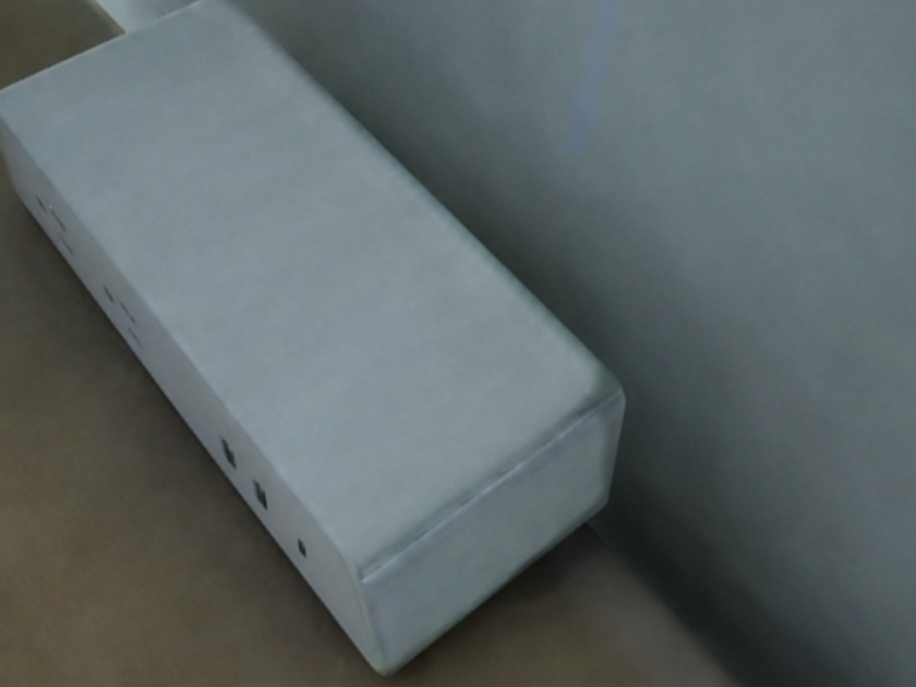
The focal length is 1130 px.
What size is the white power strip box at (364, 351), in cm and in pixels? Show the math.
Real span ≈ 18.3 cm
Edge pixels: (123, 34), (528, 567)
Span in pixels = √((528 - 123)² + (567 - 34)²) = 669 px
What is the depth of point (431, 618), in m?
0.266
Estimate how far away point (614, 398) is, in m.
0.265
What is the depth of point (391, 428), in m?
0.255
